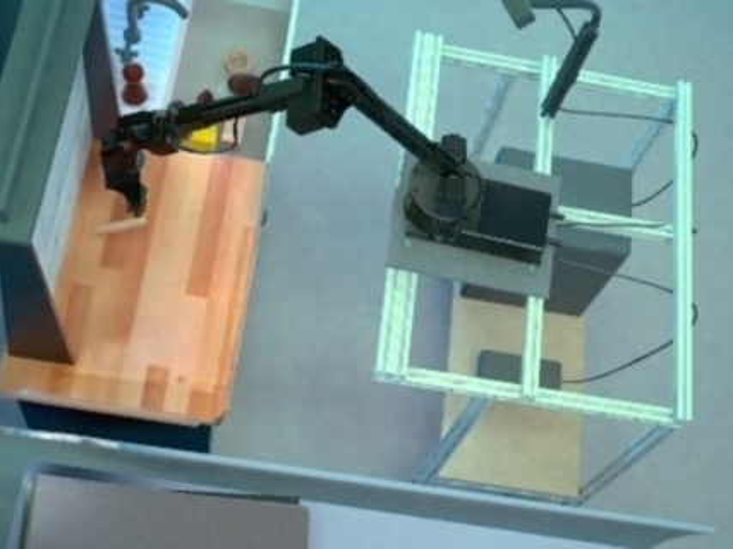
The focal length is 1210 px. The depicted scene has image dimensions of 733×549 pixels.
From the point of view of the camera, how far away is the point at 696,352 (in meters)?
2.307

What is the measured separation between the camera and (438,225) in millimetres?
1581

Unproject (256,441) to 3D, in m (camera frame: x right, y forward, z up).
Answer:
(-0.192, 2.112, -0.293)

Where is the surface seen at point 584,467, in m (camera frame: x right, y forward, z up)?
(0.395, 2.179, -0.350)

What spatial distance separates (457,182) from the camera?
152.1 cm

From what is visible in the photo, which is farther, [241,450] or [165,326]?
[241,450]

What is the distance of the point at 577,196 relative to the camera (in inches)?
74.97

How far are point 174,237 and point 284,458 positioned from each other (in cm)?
59.4

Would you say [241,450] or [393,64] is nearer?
[241,450]

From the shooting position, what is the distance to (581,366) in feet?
6.795

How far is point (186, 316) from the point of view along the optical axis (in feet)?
5.295

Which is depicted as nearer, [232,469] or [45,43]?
[45,43]

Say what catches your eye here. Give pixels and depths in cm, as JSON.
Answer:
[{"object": "light wooden stick", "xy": [129, 223], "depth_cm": 164.6}]

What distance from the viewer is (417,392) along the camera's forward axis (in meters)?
2.193

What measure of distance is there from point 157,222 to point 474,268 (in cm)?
44.1

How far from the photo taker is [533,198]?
162.2cm

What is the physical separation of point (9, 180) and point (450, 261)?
62.8 centimetres

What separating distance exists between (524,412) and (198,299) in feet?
2.168
